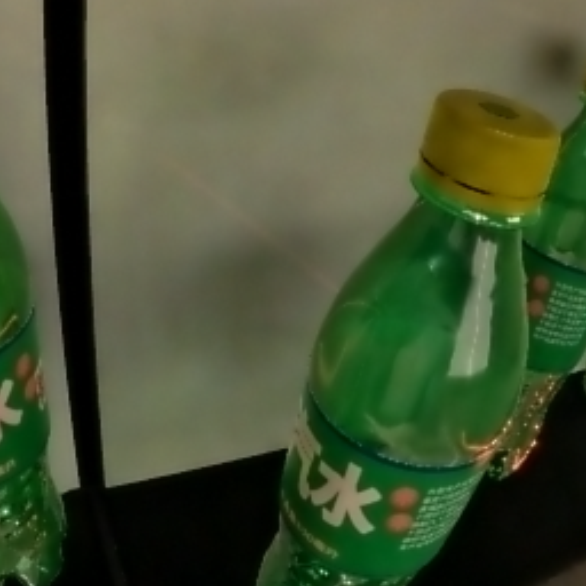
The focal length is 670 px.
the green bottle located at 404,433 depth (cm)	16.0
lens-to-surface at 545,271 distance (cm)	27.2
the surface at 161,571 depth (cm)	28.2
